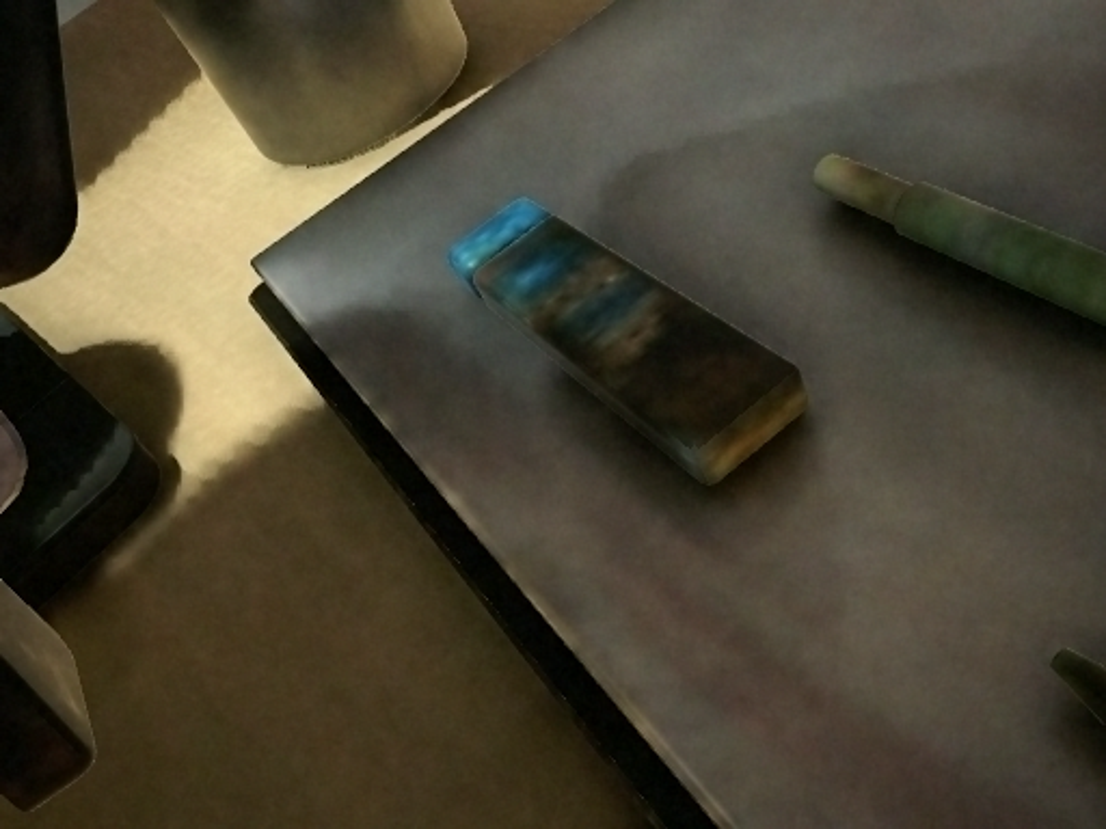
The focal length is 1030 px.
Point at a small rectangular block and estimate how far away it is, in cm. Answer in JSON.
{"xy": [558, 268], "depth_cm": 17.0}
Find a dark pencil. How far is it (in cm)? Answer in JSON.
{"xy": [1085, 676], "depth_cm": 10.0}
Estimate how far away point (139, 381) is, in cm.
25.7
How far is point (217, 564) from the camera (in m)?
0.20
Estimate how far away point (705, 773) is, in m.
0.11
